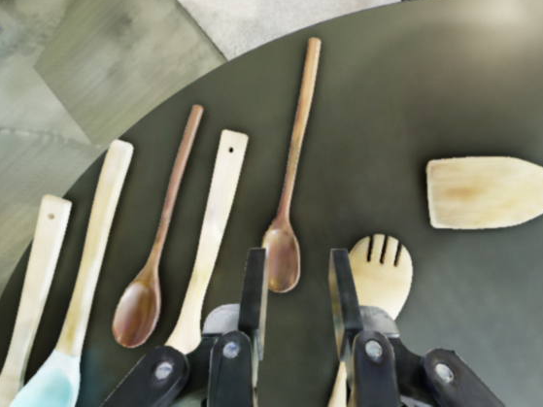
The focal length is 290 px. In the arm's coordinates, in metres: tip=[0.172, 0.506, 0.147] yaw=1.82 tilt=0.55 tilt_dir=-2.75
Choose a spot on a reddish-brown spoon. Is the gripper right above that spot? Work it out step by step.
Reddish-brown spoon: pixel (280, 230)
Spot straight below the gripper: (309, 214)
Gap right in the image ≈ -0.026 m
Gap up in the image ≈ -0.013 m
Image right, in the arm's axes = (cos(yaw), sin(yaw)) = (cos(1.82), sin(1.82)) = (-0.247, 0.969)
Image up, in the arm's axes = (-sin(yaw), cos(yaw)) = (-0.969, -0.247)
Move = gap right × image right + gap up × image up = -0.026 × (-0.247, 0.969) + (-0.013) × (-0.969, -0.247) = (0.019, -0.022) m
Target = tip + move = (0.172, 0.506) + (0.019, -0.022) = (0.191, 0.484) m
Length of the move = √(0.019² + (-0.022)²) = 0.029 m
Lined up (within 0.02 m)? 0.029 ≥ 0.02, so no
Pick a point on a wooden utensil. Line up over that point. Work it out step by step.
Wooden utensil: pixel (481, 190)
Spot straight below the gripper: (309, 214)
Gap right in the image ≈ 0.145 m
Gap up in the image ≈ 0.023 m
Image right, in the arm's axes = (cos(yaw), sin(yaw)) = (cos(1.82), sin(1.82)) = (-0.247, 0.969)
Image up, in the arm's axes = (-sin(yaw), cos(yaw)) = (-0.969, -0.247)
Move = gap right × image right + gap up × image up = 0.145 × (-0.247, 0.969) + 0.023 × (-0.969, -0.247) = (-0.058, 0.135) m
Target = tip + move = (0.172, 0.506) + (-0.058, 0.135) = (0.114, 0.641) m
Length of the move = √((-0.058)² + 0.135²) = 0.147 m
Lined up before moving (within 0.02 m)? 0.147 ≥ 0.02, so no
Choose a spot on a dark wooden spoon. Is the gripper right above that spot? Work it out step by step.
Dark wooden spoon: pixel (130, 321)
Spot straight below the gripper: (309, 214)
Gap right in the image ≈ -0.170 m
Gap up in the image ≈ -0.102 m
Image right, in the arm's axes = (cos(yaw), sin(yaw)) = (cos(1.82), sin(1.82)) = (-0.247, 0.969)
Image up, in the arm's axes = (-sin(yaw), cos(yaw)) = (-0.969, -0.247)
Move = gap right × image right + gap up × image up = -0.170 × (-0.247, 0.969) + (-0.102) × (-0.969, -0.247) = (0.141, -0.140) m
Target = tip + move = (0.172, 0.506) + (0.141, -0.140) = (0.313, 0.366) m
Length of the move = √(0.141² + (-0.140)²) = 0.199 m
Lined up (within 0.02 m)? 0.199 ≥ 0.02, so no
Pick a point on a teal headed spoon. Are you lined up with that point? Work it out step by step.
Teal headed spoon: pixel (60, 392)
Spot straight below the gripper: (309, 214)
Gap right in the image ≈ -0.248 m
Gap up in the image ≈ -0.179 m
Image right, in the arm's axes = (cos(yaw), sin(yaw)) = (cos(1.82), sin(1.82)) = (-0.247, 0.969)
Image up, in the arm's axes = (-sin(yaw), cos(yaw)) = (-0.969, -0.247)
Move = gap right × image right + gap up × image up = -0.248 × (-0.247, 0.969) + (-0.179) × (-0.969, -0.247) = (0.235, -0.196) m
Target = tip + move = (0.172, 0.506) + (0.235, -0.196) = (0.407, 0.310) m
Length of the move = √(0.235² + (-0.196)²) = 0.306 m
Lined up (within 0.02 m)? 0.306 ≥ 0.02, so no
